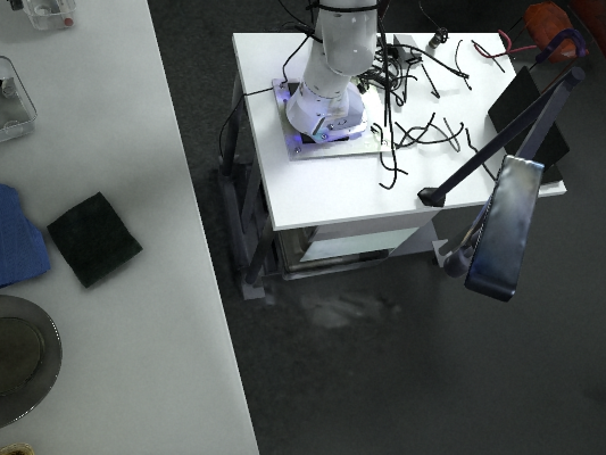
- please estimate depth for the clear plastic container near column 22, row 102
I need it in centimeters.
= 105.1
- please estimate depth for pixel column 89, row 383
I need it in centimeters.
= 86.9
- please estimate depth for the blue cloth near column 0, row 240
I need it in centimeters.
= 92.4
